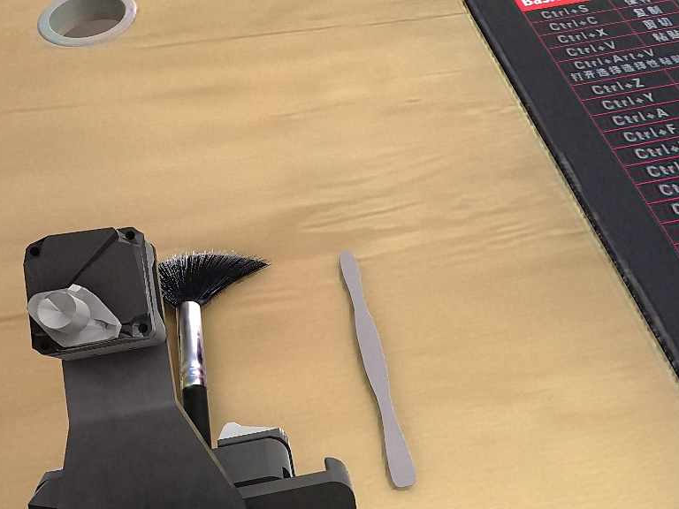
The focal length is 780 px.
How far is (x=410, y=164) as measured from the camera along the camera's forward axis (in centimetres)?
40.9

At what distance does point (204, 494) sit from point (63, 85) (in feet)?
1.124

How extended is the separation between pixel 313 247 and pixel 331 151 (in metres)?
0.067

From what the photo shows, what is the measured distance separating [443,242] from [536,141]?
0.288ft

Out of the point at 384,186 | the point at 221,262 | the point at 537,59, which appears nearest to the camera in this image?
the point at 221,262

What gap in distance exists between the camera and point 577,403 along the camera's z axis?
0.318 m

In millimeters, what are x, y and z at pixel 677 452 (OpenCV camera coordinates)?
(131, 77, 303)

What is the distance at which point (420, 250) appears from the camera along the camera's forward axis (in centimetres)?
37.2

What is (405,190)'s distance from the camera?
39.7 centimetres

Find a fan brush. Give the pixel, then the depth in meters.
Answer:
[186, 284], 0.355 meters

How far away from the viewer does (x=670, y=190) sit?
388 mm

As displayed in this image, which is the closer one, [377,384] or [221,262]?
[377,384]

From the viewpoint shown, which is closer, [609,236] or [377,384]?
[377,384]

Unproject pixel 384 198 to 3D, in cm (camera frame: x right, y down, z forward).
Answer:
(2.3, -2.8, 39.4)

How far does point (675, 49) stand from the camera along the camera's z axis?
1.504 ft

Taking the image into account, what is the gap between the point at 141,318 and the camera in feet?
0.556

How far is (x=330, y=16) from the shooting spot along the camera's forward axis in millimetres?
497
